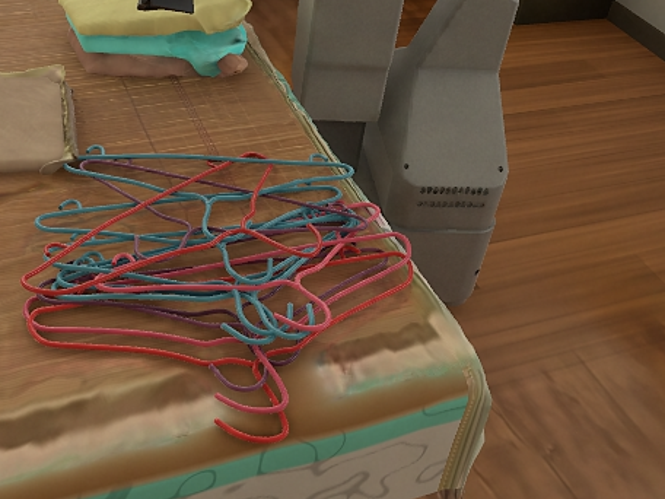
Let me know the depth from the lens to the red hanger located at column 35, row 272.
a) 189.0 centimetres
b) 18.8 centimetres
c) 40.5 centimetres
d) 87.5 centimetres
d
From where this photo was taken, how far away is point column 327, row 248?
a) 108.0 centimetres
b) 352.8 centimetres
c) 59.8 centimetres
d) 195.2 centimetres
a
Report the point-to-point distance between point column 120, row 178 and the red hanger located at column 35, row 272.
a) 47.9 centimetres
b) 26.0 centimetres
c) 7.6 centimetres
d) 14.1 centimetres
b
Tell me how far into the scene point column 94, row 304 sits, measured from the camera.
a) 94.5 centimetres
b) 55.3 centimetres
a
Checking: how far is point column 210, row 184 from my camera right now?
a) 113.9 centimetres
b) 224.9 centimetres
a
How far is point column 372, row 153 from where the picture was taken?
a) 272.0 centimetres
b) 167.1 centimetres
b
